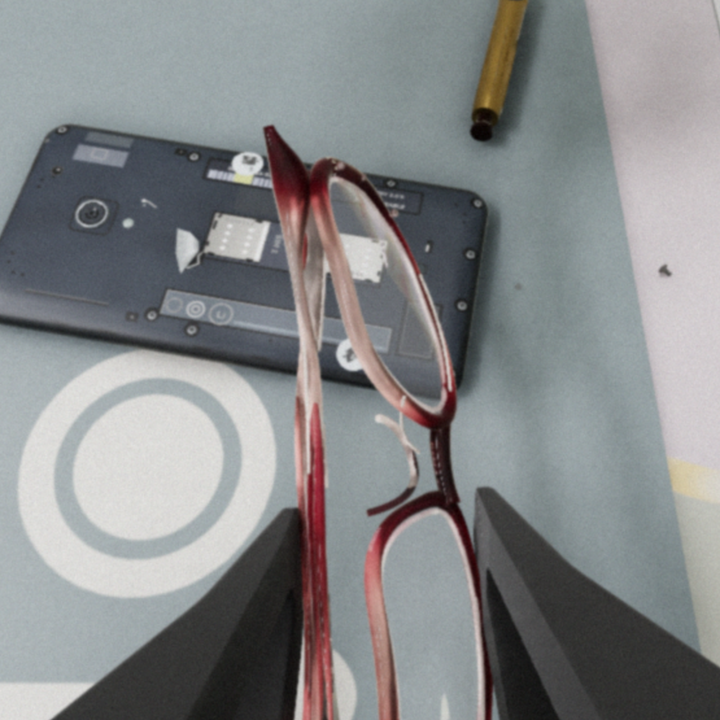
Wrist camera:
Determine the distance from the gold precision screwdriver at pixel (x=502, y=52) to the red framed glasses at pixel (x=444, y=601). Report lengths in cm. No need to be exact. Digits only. 20
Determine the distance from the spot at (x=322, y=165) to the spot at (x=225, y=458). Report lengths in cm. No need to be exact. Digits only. 9
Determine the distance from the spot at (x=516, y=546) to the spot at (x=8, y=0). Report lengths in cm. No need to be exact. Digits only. 28
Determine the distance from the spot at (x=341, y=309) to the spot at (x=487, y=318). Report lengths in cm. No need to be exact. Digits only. 10
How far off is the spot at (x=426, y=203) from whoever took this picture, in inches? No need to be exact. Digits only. 8
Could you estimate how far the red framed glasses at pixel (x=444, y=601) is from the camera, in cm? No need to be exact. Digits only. 10
